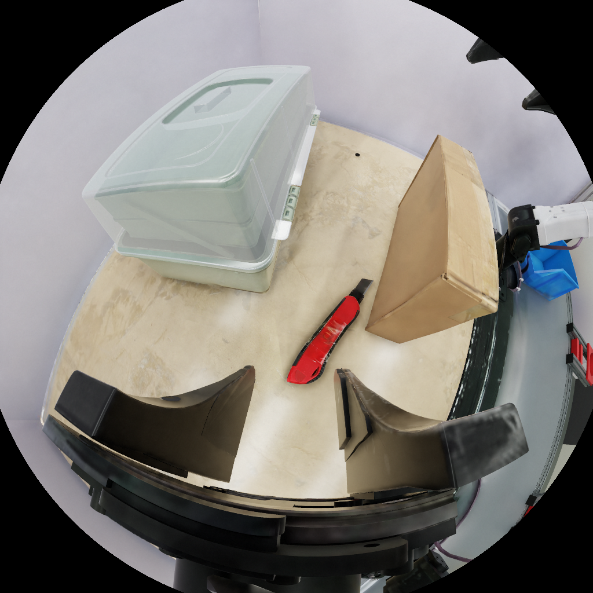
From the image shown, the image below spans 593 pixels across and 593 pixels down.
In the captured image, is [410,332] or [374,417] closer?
[374,417]

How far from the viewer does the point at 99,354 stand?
0.273 meters

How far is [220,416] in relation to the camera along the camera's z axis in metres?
0.086

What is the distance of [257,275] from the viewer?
0.246 metres

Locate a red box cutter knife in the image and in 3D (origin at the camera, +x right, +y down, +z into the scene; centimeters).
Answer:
(318, 343), at (2.8, 6.1, 27.7)

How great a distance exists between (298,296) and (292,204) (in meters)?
0.135

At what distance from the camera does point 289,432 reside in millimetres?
254

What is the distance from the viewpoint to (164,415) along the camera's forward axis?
4.8 centimetres

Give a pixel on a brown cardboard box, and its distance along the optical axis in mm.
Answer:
[439, 285], 137 mm

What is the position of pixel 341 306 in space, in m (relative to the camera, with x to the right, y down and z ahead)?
(0.062, 0.014, 0.296)

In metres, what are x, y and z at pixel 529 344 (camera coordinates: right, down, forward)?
(0.532, 0.109, 0.286)

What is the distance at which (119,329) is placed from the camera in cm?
29.0

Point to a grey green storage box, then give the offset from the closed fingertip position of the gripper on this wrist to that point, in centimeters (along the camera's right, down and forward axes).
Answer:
(202,211), offset (-6.9, -10.8, 1.0)

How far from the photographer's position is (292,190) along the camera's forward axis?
24.0cm

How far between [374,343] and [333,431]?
0.138m

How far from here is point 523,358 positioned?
0.276 m

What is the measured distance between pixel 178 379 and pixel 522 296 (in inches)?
28.78

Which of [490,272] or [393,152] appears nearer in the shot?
[490,272]

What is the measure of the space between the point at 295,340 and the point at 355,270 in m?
0.144
